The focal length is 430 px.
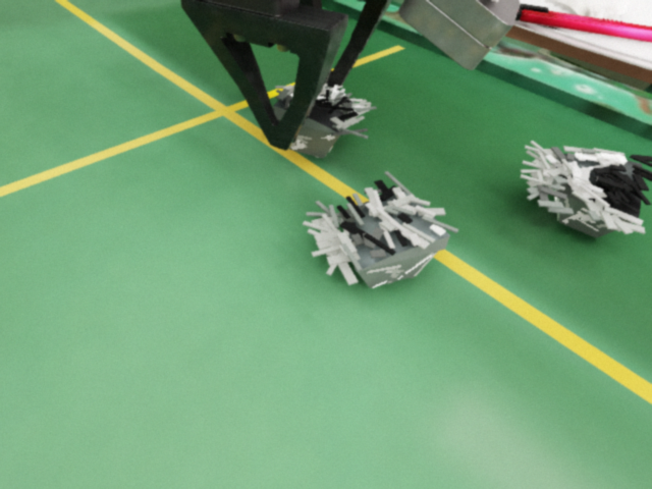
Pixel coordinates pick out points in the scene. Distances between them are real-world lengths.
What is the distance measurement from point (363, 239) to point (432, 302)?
0.045 meters

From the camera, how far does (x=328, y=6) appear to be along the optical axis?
458mm

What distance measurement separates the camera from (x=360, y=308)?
193 mm

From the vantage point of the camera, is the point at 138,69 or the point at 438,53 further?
the point at 438,53

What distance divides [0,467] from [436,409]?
0.151 m

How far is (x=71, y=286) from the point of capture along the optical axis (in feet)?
0.635

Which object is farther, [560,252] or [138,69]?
[138,69]

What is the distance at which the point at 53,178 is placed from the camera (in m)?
0.244

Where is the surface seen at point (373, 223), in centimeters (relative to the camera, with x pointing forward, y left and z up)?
(19.1, -2.1, 0.9)

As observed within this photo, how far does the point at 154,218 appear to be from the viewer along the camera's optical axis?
0.742ft

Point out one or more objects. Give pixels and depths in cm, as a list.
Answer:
- red craft knife [530, 17]: 37.3 cm

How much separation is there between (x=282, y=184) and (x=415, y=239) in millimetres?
103

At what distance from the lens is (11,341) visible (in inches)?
6.83

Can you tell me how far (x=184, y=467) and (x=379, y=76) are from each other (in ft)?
1.024

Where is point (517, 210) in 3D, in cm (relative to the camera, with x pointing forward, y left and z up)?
(24.5, -10.9, 1.9)

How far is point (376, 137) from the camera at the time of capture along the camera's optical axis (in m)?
0.291

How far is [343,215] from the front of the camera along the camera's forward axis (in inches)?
7.80
